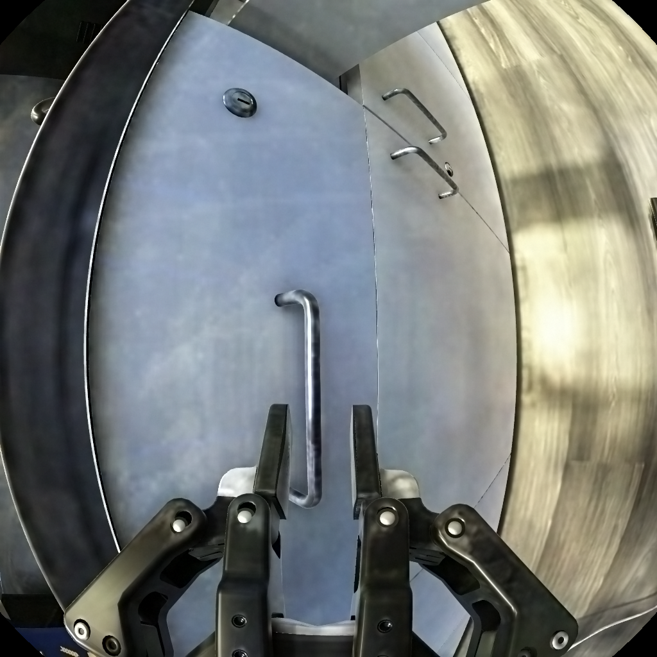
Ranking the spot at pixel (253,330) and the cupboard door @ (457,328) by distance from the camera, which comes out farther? The cupboard door @ (457,328)
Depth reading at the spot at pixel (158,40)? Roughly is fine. Approx. 8 cm
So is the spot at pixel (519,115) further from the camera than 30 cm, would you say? Yes
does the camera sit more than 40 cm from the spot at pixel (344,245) No
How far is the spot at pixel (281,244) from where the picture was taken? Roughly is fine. Approx. 15 cm
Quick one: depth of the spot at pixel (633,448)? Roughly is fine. Approx. 41 cm
